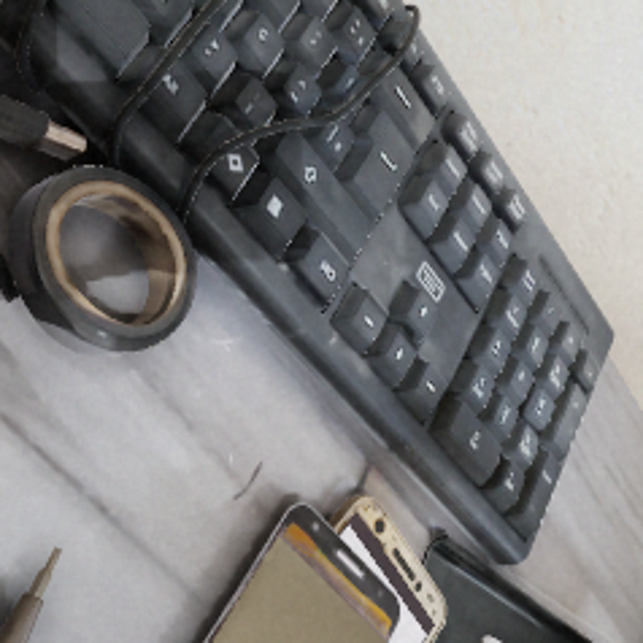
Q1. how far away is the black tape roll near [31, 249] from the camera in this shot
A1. 24.9 cm.

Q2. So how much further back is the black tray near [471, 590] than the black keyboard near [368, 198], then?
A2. 5.0 cm.

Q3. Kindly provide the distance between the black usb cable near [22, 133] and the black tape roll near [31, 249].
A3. 3.1 cm.

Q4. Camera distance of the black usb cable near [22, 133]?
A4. 25.6 cm.

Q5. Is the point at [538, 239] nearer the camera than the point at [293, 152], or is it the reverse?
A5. The point at [293, 152].

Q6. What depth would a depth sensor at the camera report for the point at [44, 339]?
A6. 26.3 cm.

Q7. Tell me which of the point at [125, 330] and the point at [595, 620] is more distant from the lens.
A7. The point at [595, 620].

